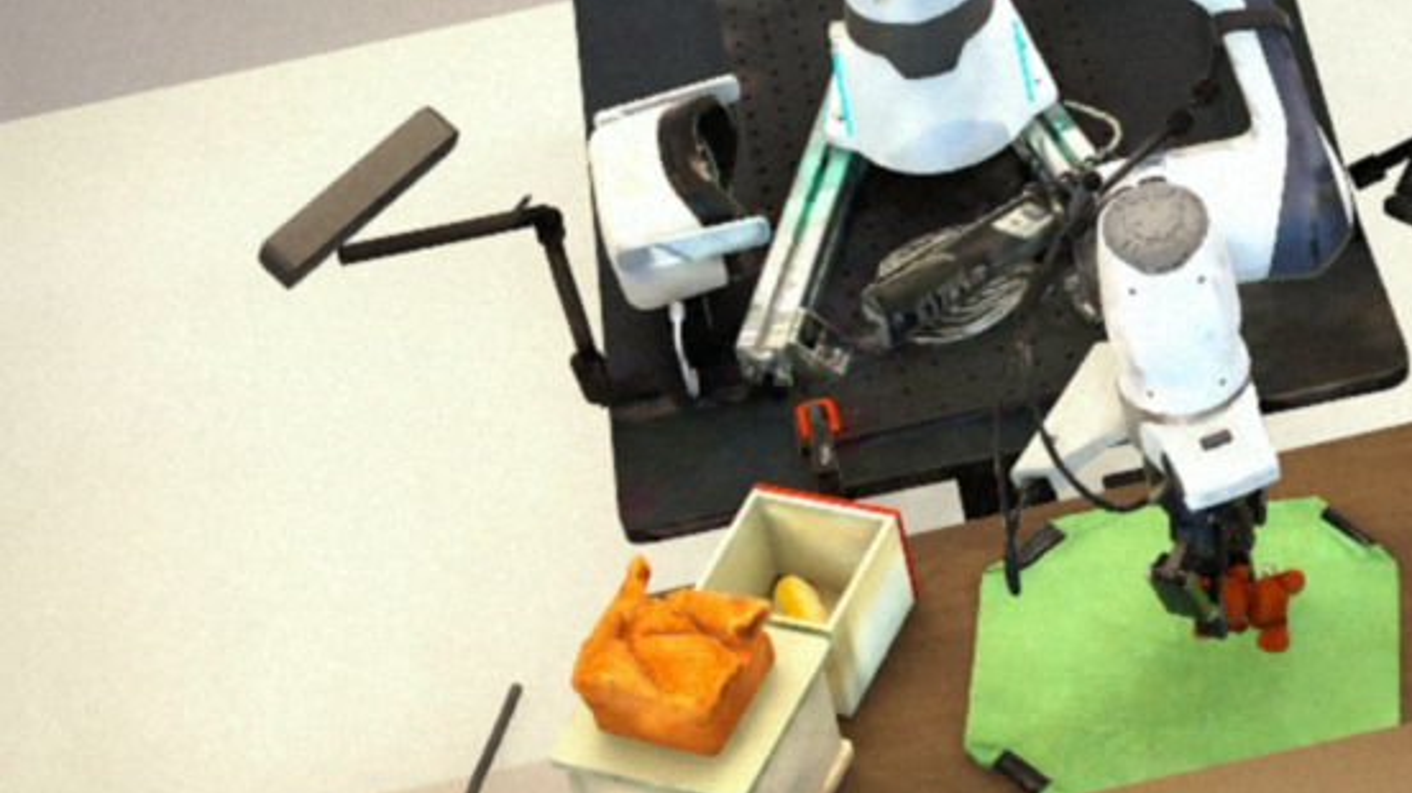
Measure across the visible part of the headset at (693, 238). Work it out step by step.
True size: about 12.5 cm
Endpoints: (608, 257), (766, 223)
Size in the image = sqrt((766 - 608)^2 + (257 - 223)^2) = 162 px
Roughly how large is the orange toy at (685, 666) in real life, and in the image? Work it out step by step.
True size: about 11.7 cm
Endpoints: (591, 633), (756, 691)
Size in the image = sqrt((756 - 591)^2 + (691 - 633)^2) = 175 px
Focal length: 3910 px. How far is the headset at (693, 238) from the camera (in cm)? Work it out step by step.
Distance = focal length * true size / size in the image = 3910 * 12.5 / 162 = 301.7 cm
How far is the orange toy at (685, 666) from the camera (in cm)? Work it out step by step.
Distance = focal length * true size / size in the image = 3910 * 11.7 / 175 = 261.4 cm
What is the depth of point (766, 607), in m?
2.597
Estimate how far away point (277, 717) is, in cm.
386.5
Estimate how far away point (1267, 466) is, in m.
2.507
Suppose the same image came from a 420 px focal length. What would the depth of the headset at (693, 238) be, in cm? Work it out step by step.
Distance = focal length * true size / size in the image = 420 * 12.5 / 162 = 32.4 cm
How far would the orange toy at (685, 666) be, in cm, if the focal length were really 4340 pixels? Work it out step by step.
Distance = focal length * true size / size in the image = 4340 * 11.7 / 175 = 290.2 cm
